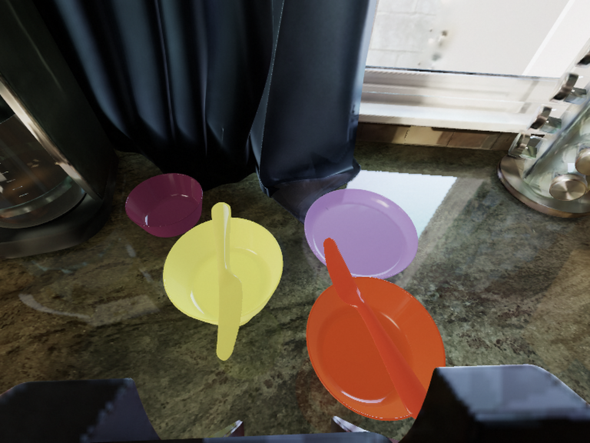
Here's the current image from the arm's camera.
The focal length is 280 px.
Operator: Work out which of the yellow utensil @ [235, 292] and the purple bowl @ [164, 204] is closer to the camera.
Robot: the yellow utensil
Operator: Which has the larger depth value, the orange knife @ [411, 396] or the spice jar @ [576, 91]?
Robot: the spice jar
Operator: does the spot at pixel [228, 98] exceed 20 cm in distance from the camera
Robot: yes
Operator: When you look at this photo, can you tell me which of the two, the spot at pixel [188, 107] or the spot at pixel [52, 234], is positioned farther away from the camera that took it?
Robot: the spot at pixel [188, 107]
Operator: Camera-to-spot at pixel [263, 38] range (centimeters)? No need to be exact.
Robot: 41 cm
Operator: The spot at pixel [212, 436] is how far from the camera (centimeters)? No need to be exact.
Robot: 10 cm
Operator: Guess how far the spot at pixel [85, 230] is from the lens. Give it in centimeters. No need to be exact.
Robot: 45 cm
